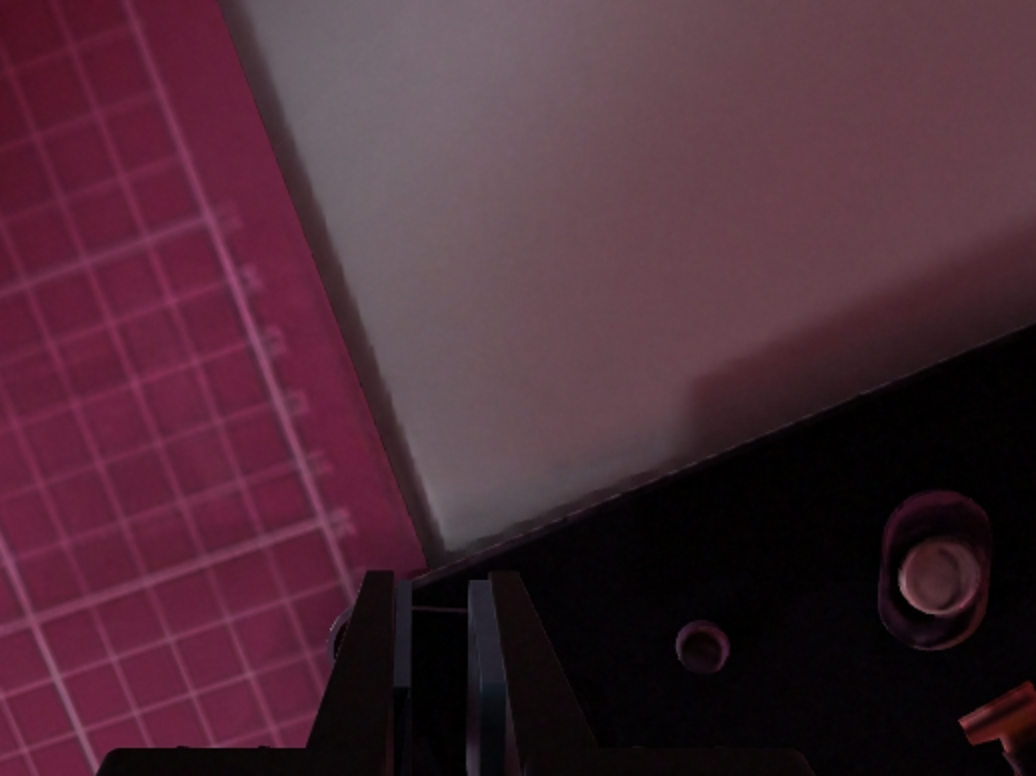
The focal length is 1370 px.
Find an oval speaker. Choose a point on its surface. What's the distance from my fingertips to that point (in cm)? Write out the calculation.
Where the fingertips would meet: pixel (441, 671), depth: about 19.9 cm
Oval speaker: pixel (925, 527), depth: about 21.0 cm
Ahead = object depth - fingertip depth = 21.0 - 19.9 = 1.1 cm
Right of the fingertips: about 7.4 cm
Down from the fingertips: about -2.1 cm
Distance = sqrt(ahead^2 + right^2 + down^2) = sqrt(1.1^2 + 7.4^2 + (-2.1)^2) = 7.8 cm
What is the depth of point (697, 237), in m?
0.209
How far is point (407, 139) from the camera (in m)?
0.207
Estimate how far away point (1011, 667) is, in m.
0.220
